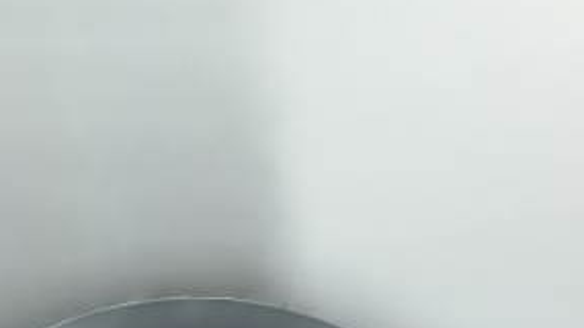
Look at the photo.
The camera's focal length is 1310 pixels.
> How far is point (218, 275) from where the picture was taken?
0.181 m
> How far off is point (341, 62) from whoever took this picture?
0.173 m
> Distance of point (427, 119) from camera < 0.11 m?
Nope
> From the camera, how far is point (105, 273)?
0.181 m
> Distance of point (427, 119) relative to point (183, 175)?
0.033 m
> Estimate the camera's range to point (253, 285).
0.182 m
